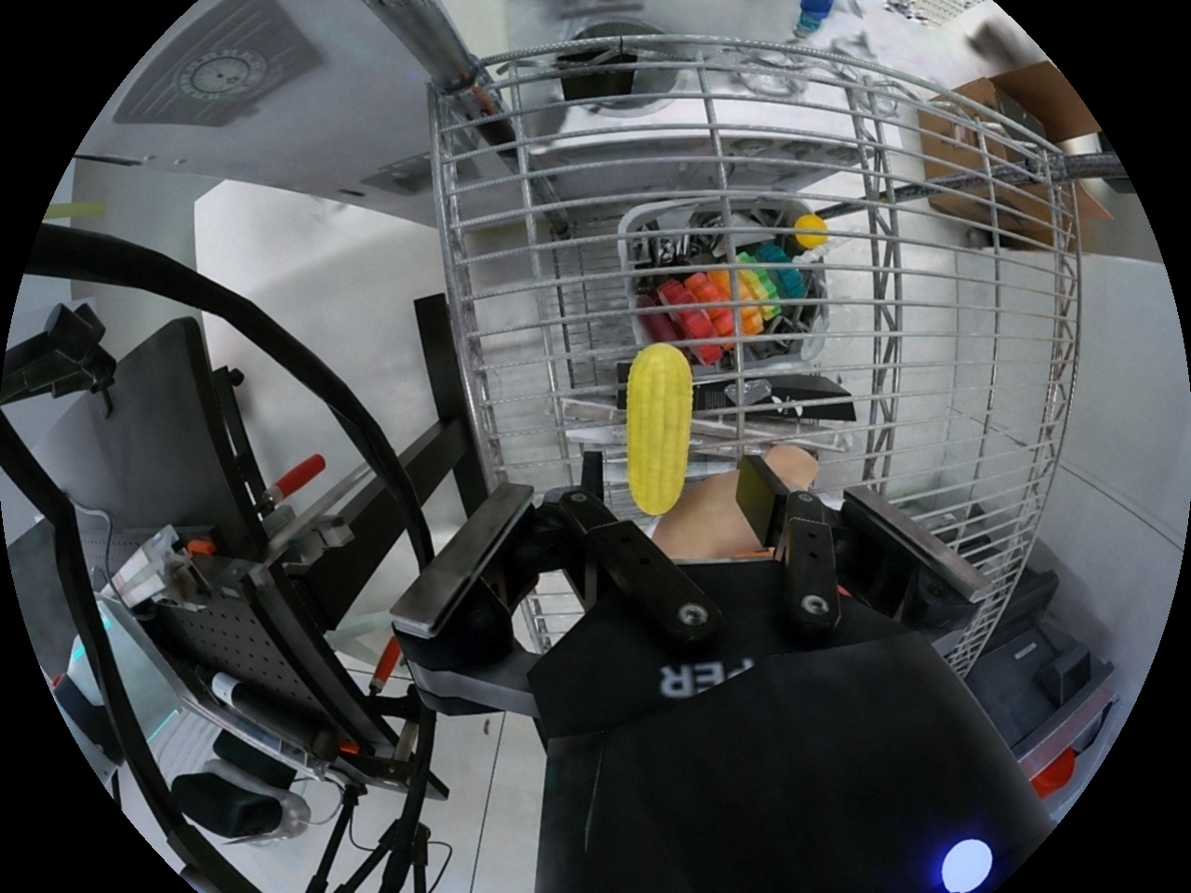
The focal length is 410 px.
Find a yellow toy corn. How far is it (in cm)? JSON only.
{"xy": [664, 402], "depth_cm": 19.0}
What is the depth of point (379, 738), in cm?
31.3
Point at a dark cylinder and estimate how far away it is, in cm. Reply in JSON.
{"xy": [284, 715], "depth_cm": 26.2}
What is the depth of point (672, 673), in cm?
6.3
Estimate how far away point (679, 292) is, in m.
0.553
